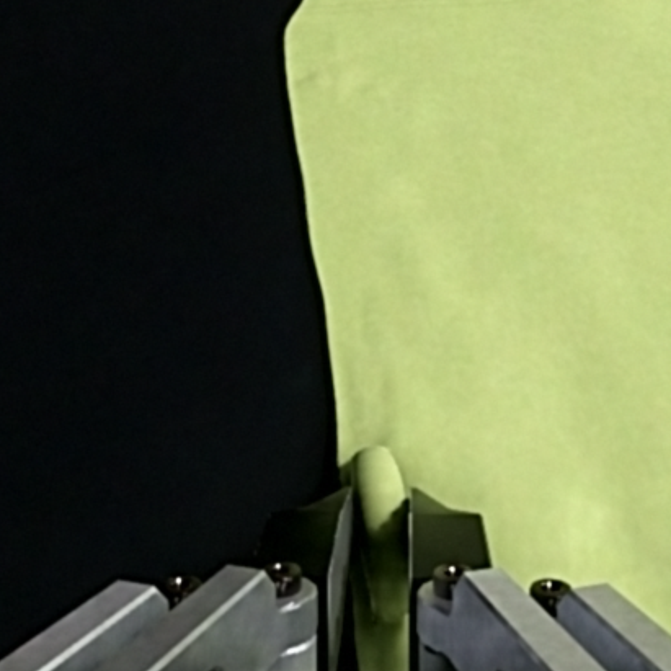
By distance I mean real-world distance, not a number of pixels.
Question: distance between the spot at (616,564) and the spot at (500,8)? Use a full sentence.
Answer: Between the spot at (616,564) and the spot at (500,8), the distance is 20.1 centimetres.

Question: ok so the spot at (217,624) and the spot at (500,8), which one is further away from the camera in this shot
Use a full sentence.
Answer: Of the two, the spot at (217,624) and the spot at (500,8), the farther is the spot at (500,8).

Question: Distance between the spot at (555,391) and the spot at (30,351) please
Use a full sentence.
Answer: The segment joining the spot at (555,391) and the spot at (30,351) has a length of 12.7 centimetres.

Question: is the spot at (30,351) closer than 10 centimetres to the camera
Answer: no

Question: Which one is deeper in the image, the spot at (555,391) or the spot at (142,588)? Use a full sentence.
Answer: Ranking the spot at (142,588) and the spot at (555,391) by depth, the farther comes out as the spot at (555,391).

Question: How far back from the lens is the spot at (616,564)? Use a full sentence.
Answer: The camera sees the spot at (616,564) at a depth of 20.0 centimetres.

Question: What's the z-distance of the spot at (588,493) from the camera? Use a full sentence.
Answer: From where the picture was taken, the spot at (588,493) is about 20.9 centimetres away.

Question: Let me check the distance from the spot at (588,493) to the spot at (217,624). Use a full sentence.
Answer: The real-world distance between the spot at (588,493) and the spot at (217,624) is approximately 11.3 centimetres.

